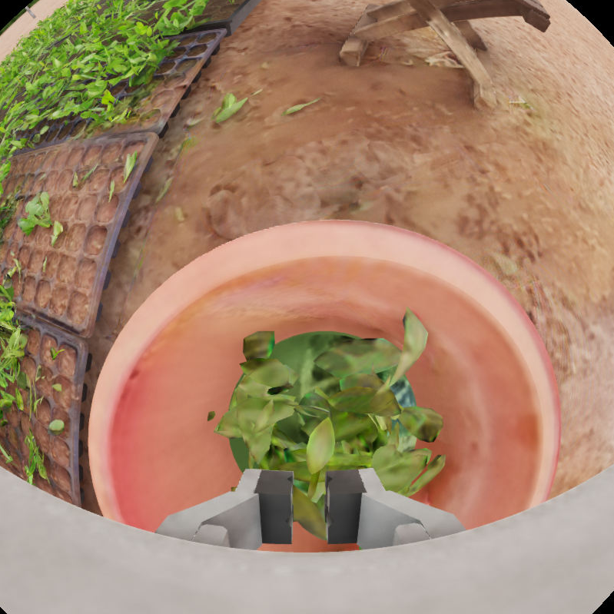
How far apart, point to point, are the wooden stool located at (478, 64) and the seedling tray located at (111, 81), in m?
approx. 0.558 meters
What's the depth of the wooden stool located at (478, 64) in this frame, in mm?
approx. 272 millimeters
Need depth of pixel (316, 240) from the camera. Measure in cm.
approx. 9.9 centimeters
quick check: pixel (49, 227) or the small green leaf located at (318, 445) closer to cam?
the small green leaf located at (318, 445)
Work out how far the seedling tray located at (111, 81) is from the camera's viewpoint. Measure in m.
approx. 0.266 meters
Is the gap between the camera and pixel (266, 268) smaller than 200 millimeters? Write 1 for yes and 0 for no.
1
